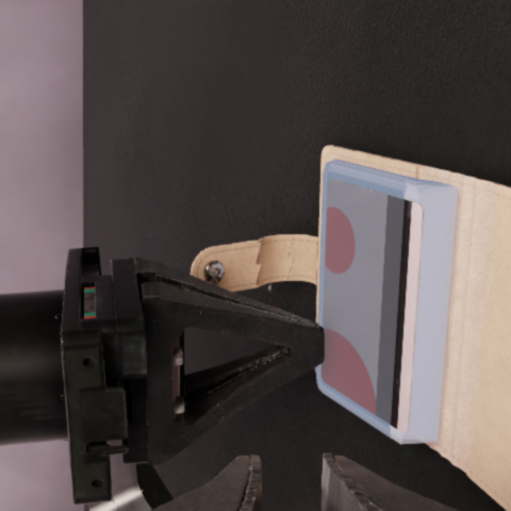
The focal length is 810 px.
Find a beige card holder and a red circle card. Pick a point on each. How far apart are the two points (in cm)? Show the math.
Beige card holder: pixel (504, 305), depth ≈ 25.6 cm
Red circle card: pixel (413, 210), depth ≈ 27.4 cm
Offset across the image ≈ 4.0 cm
Depth offset = 27.4 - 25.6 = 1.8 cm
Total distance = √(offset across the image² + depth offset²) = √(4.0² + 1.8²) = 4.4 cm
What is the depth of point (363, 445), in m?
0.35
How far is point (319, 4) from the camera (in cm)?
32.9
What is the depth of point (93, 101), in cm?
56.8
